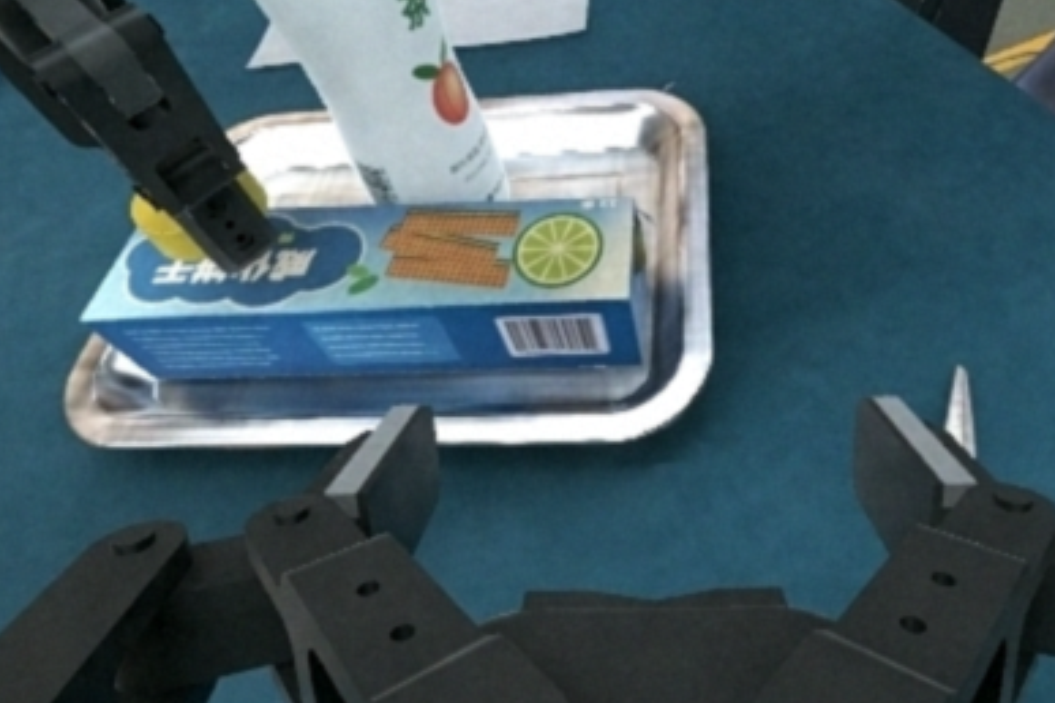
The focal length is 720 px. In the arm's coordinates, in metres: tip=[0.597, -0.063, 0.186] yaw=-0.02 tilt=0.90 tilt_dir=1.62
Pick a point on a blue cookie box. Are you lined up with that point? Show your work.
Blue cookie box: pixel (347, 271)
Where the gripper would land, going straight down: (675, 572)
Error right in the picture ≈ -0.114 m
Error up in the picture ≈ 0.102 m
Picture right, in the arm's axes = (cos(yaw), sin(yaw)) = (cos(-0.02), sin(-0.02)) = (1.000, -0.020)
Picture up, in the arm's axes = (-sin(yaw), cos(yaw)) = (0.020, 1.000)
Move = error right × picture right + error up × picture up = -0.114 × (1.000, -0.020) + 0.102 × (0.020, 1.000) = (-0.112, 0.104) m
Target = tip + move = (0.597, -0.063) + (-0.112, 0.104) = (0.485, 0.041) m
Length of the move = √((-0.112)² + 0.104²) = 0.153 m
Lined up (within 0.02 m)? 0.153 ≥ 0.02, so no
